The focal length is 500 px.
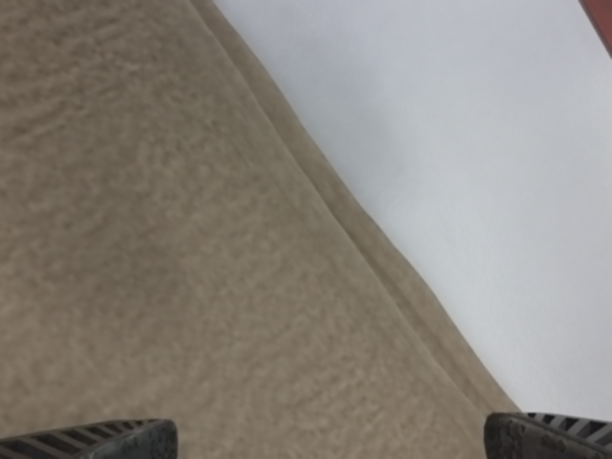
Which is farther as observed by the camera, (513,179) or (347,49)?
(513,179)

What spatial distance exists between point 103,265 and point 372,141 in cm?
10.7

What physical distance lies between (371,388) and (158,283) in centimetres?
7.3

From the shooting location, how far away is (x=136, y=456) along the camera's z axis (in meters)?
0.074

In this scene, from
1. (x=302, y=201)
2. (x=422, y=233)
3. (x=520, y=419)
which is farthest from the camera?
(x=422, y=233)

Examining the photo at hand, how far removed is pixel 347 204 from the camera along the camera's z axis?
17.6 centimetres

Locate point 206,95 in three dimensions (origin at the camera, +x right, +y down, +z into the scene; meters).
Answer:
(-0.031, -0.042, 0.157)

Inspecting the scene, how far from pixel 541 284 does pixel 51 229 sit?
184mm

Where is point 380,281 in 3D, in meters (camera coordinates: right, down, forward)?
(0.025, 0.018, 0.168)

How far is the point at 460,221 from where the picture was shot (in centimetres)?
20.0

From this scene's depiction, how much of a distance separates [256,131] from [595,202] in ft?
0.557

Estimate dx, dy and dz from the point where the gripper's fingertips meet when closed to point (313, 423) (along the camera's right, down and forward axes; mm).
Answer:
(-2, 17, 50)

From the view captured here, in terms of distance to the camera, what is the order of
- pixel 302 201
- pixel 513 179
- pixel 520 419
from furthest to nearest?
pixel 513 179 → pixel 302 201 → pixel 520 419

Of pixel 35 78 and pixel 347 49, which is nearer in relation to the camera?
pixel 35 78

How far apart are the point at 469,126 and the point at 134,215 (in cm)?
14.5

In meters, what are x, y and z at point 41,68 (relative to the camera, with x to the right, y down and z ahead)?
(-0.074, -0.045, 0.140)

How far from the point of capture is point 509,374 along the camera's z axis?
192mm

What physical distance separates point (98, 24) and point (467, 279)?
0.155 metres

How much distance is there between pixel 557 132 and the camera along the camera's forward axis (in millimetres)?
236

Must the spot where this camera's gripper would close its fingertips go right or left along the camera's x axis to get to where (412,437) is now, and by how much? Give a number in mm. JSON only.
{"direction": "right", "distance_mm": 29}

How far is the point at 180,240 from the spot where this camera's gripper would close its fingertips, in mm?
72

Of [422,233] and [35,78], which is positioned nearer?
[35,78]

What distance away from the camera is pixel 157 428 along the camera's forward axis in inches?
3.25

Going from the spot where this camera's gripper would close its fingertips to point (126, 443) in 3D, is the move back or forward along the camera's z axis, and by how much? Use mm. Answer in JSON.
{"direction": "back", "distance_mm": 27}

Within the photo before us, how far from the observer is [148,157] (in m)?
0.146

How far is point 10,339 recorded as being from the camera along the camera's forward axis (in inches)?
4.79

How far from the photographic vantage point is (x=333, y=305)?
15.8 centimetres
